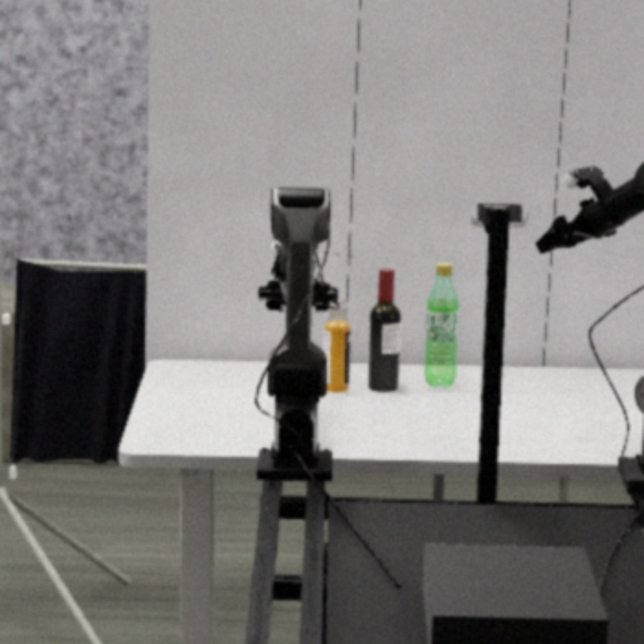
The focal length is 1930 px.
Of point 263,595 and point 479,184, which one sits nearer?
point 263,595

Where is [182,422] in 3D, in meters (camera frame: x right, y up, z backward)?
(-0.254, -0.184, -3.497)

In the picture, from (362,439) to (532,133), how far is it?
0.756 metres

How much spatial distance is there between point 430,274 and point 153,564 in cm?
135.5

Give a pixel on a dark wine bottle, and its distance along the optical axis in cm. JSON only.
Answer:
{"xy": [382, 375], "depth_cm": 369.6}

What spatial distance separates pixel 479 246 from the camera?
12.597 feet

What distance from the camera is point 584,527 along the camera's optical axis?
3052 millimetres

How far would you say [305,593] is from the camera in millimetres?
2704

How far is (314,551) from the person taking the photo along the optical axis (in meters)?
2.874

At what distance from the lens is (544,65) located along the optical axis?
3.746 metres

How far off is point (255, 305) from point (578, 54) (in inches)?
31.51

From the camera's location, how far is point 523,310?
387.4 centimetres

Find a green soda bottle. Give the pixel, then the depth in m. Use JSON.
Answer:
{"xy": [437, 373], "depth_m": 3.720}

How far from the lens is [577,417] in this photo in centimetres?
357.9

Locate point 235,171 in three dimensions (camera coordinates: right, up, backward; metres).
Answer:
(-0.170, 0.297, -3.804)

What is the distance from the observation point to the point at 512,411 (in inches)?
141.87

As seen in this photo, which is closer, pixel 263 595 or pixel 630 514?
pixel 263 595

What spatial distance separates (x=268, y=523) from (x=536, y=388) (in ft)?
3.084

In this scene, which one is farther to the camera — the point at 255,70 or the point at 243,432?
the point at 255,70
